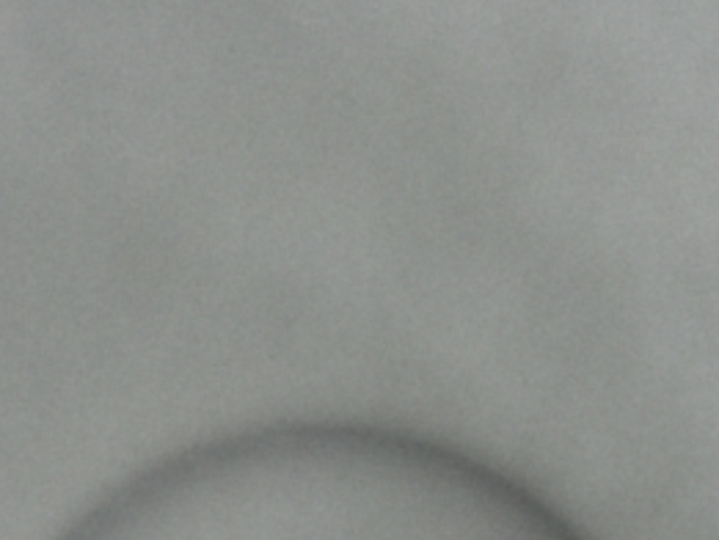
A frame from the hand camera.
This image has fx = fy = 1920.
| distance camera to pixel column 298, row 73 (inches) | 4.6 |
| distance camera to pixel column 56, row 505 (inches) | 6.3 |
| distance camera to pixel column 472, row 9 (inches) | 4.3 |
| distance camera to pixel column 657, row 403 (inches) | 5.4 |
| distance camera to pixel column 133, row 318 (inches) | 5.6 |
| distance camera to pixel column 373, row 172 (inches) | 5.0 |
